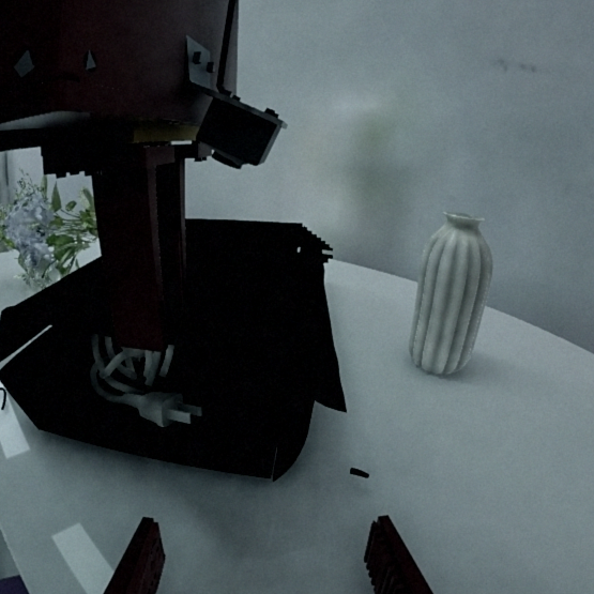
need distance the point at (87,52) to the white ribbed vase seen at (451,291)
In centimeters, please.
Approximately 26.2 cm.
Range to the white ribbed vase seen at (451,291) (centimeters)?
Roughly 25.9 cm.
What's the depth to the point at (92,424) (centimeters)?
19.5 cm or so.
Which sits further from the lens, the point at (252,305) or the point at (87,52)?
Probably the point at (252,305).
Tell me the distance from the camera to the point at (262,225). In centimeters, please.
The point at (262,225) sits about 40.6 cm away.
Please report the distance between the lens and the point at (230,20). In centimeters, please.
Approximately 11.4 cm.
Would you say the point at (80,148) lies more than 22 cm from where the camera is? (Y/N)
N
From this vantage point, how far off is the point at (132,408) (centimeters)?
21.7 cm.
